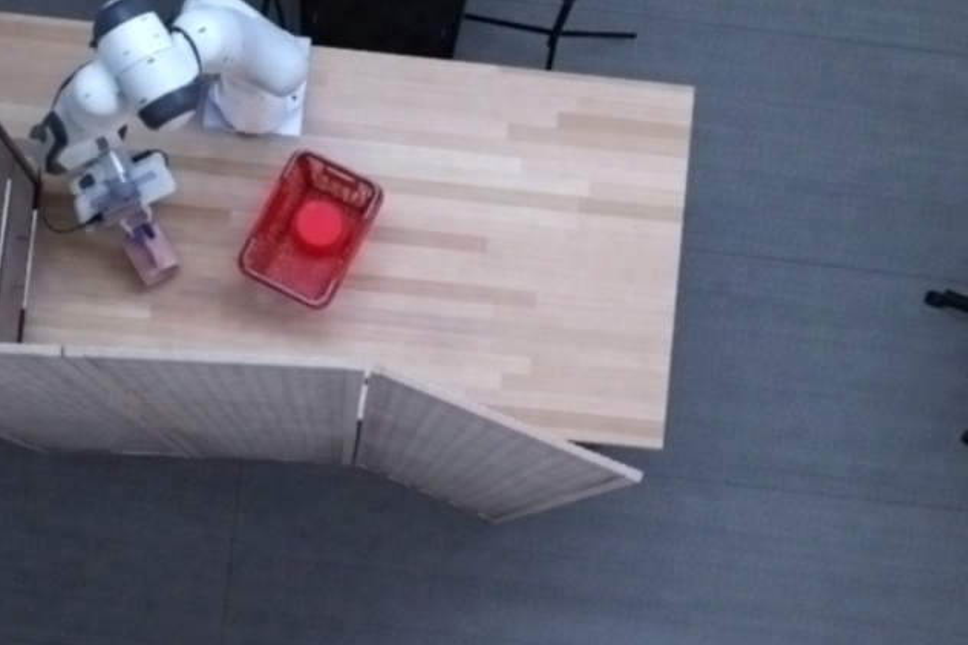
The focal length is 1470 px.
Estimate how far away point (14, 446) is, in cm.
376.9
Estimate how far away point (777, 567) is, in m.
3.823
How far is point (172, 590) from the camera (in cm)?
376.8
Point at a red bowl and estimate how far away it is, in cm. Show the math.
Pixel: (325, 233)
Endpoints: (319, 199), (319, 257)
Size in the image = 257 - 199 = 58 px
Actual size: about 11.6 cm
Distance = focal length * actual size / size in the image = 1470 * 11.6 / 58 = 294.0 cm
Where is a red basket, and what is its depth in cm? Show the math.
Pixel: (300, 160)
Endpoints: (277, 292), (344, 165)
Size in the image = sqrt((344 - 277)^2 + (292 - 165)^2) = 144 px
Actual size: about 28.4 cm
Distance = focal length * actual size / size in the image = 1470 * 28.4 / 144 = 289.9 cm
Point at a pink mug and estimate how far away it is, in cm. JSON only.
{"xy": [155, 253], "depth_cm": 289.7}
